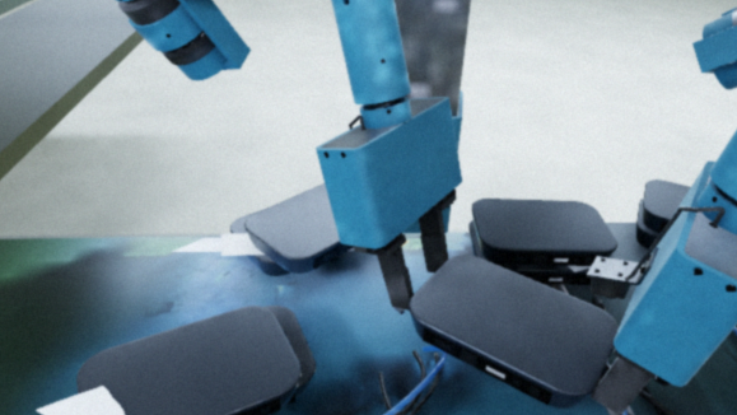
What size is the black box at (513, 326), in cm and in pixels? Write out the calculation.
Physical size ≈ 16.3 cm
Endpoints: (425, 282), (603, 371)
Size in pixels = √((603 − 425)² + (371 − 282)²) = 199 px
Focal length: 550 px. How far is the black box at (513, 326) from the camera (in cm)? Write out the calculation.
Depth = focal length × physical size ÷ size in pixels = 550 × 16.3 ÷ 199 = 45.1 cm
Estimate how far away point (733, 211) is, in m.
0.32
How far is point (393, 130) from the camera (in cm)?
43.0
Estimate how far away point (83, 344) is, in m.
0.54
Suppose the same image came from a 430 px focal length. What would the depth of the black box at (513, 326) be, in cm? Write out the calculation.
Depth = focal length × physical size ÷ size in pixels = 430 × 16.3 ÷ 199 = 35.2 cm
